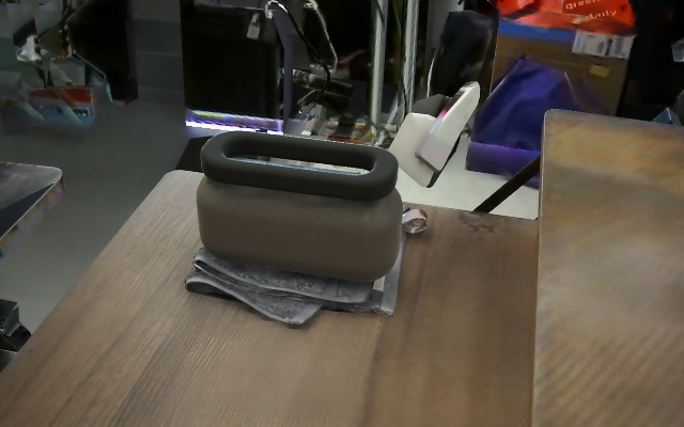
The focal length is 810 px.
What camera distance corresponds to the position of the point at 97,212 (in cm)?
214.6

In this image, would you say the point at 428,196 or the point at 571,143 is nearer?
the point at 571,143

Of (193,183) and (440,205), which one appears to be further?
(440,205)

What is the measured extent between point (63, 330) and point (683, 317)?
19.08 inches

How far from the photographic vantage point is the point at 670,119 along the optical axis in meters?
0.772

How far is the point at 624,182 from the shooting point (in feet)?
2.197

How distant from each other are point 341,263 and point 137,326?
0.183m

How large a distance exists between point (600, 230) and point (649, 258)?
1.71 inches

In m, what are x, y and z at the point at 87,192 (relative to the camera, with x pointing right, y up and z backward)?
(-0.701, 0.057, -2.231)

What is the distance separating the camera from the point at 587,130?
2.450ft

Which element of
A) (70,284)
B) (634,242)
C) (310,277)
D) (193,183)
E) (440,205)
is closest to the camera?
(634,242)

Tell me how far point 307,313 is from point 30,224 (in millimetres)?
284

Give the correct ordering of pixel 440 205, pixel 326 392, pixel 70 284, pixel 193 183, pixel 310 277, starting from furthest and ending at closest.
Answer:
pixel 440 205 > pixel 70 284 > pixel 193 183 > pixel 310 277 > pixel 326 392

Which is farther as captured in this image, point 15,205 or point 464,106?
point 15,205

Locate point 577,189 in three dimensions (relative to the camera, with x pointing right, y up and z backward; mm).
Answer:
(190, 19, -655)

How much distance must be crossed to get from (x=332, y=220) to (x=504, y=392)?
19.6 cm

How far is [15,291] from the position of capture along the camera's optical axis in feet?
6.092

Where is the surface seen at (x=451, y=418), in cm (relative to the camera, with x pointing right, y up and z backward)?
(8.3, -15.6, -61.5)

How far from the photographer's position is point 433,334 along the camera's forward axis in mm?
695

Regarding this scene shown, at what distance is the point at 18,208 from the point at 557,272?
0.501 metres

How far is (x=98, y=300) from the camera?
72.1cm

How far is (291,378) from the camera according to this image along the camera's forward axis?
64.6cm

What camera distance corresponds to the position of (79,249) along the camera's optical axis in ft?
6.578
